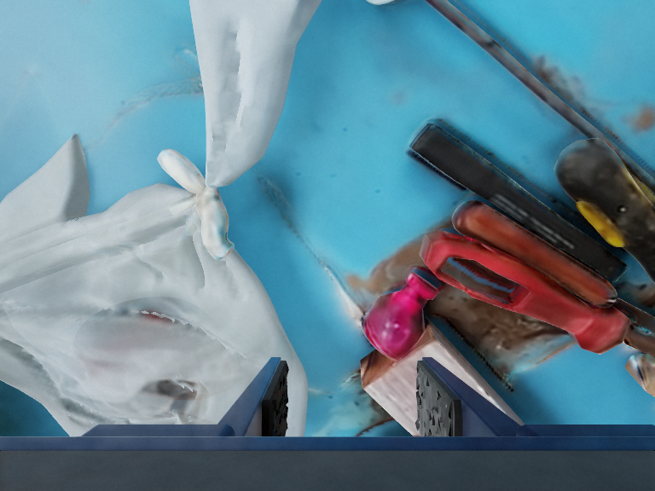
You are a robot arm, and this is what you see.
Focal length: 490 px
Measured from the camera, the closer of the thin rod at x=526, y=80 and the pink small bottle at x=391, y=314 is the thin rod.
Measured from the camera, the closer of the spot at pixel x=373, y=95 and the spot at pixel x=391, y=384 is the spot at pixel x=373, y=95.
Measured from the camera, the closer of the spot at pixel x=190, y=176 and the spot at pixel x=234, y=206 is the spot at pixel x=190, y=176.
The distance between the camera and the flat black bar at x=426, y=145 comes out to 228 millimetres.
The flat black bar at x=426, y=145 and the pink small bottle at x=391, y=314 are 90 millimetres apart.
